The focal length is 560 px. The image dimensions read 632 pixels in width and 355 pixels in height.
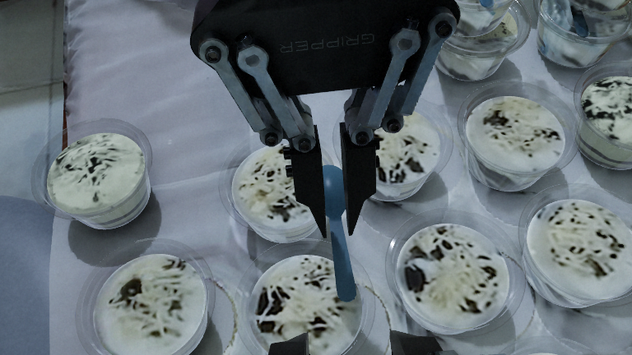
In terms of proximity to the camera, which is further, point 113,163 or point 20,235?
point 20,235

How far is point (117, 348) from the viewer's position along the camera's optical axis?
312mm

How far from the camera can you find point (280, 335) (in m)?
0.310

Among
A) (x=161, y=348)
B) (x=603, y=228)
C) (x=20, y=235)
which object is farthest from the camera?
(x=20, y=235)

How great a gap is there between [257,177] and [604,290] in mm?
216

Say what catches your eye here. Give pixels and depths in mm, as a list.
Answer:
- open dessert cup [496,144]: 370 mm

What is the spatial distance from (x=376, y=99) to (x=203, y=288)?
0.588ft

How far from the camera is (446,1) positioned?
189 millimetres

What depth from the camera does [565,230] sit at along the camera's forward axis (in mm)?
335

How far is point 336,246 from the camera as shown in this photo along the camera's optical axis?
10.68 inches

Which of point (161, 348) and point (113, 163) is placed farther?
point (113, 163)

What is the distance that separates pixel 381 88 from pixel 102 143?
0.817 ft

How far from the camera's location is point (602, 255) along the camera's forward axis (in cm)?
32.7

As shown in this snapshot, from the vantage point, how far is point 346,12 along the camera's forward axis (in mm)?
188

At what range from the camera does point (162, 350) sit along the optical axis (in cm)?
31.0

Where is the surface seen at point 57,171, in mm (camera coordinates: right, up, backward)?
(-173, 4, -375)

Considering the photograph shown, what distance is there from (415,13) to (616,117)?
0.251 metres

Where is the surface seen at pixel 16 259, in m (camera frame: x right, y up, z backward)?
(-0.306, -0.084, -0.574)
